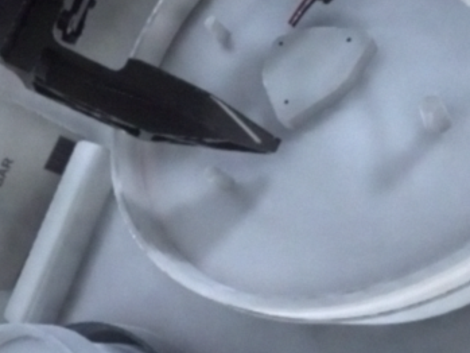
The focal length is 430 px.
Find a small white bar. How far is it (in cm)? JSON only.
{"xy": [76, 208], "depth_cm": 28.5}
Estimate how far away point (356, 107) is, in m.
0.14
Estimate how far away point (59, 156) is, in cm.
32.9
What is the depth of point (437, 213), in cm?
11.1
